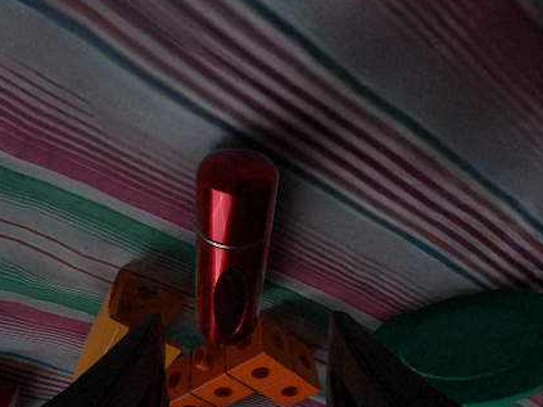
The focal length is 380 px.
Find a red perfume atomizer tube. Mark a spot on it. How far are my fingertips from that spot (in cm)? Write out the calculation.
Where the fingertips would meet: pixel (243, 334), depth ≈ 9.7 cm
Red perfume atomizer tube: pixel (227, 212), depth ≈ 10.3 cm
Forward = object depth − fingertip depth = 10.3 − 9.7 = 0.6 cm
Right of the fingertips ≈ -0.4 cm
Down from the fingertips ≈ -3.1 cm
Straight-line distance = √(forward² + right² + down²) = √(0.6² + (-0.4)² + (-3.1)²) = 3.2 cm
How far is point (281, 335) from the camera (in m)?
0.164
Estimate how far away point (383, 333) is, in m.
0.161
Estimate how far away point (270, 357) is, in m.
0.148
